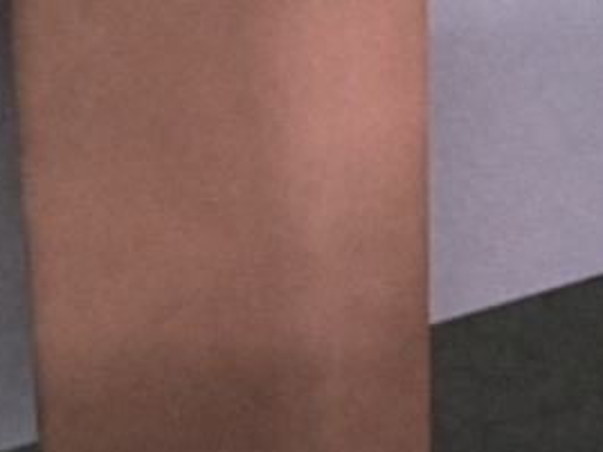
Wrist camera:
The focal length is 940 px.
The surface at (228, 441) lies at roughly six centimetres from the camera.
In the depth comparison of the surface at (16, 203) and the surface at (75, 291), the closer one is the surface at (75, 291).
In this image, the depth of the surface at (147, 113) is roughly six centimetres.
